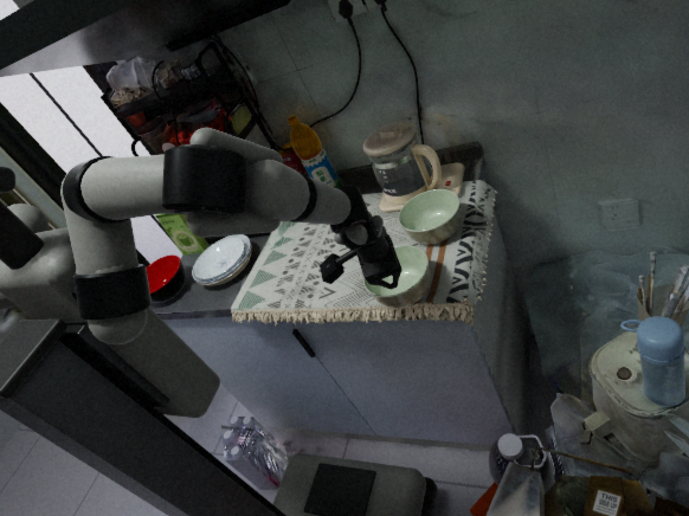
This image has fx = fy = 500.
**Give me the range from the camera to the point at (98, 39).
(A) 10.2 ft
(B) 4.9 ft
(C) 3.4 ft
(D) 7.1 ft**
C

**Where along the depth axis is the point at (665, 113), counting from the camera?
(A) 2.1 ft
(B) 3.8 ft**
B

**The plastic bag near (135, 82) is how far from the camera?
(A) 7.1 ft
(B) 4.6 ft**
B

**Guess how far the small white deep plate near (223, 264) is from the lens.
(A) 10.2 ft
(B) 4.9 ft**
B

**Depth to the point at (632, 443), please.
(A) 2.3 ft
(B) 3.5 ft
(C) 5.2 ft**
B

